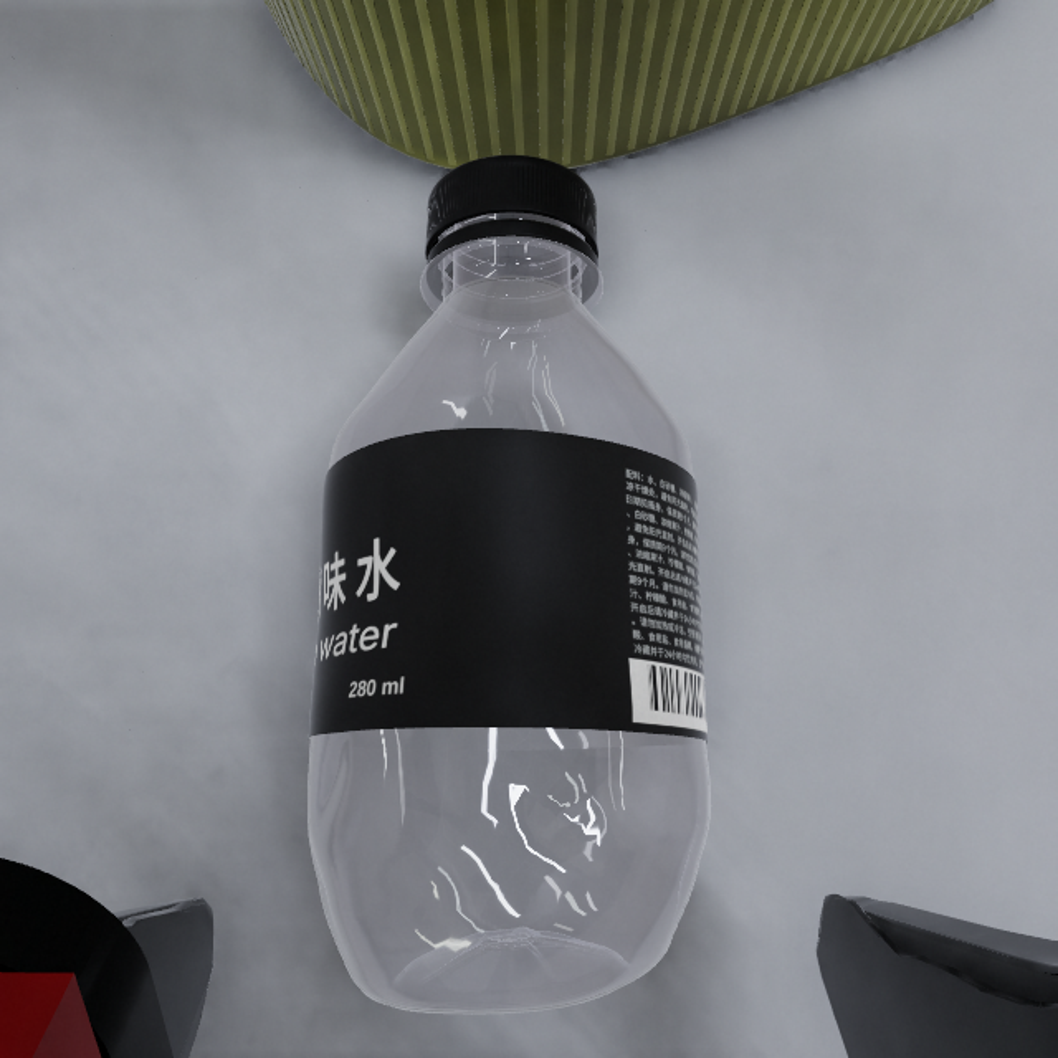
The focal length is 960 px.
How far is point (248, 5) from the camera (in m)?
0.231
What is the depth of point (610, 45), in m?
0.178
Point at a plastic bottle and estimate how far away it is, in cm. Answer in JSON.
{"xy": [506, 650], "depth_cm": 12.7}
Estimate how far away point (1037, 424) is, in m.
0.200
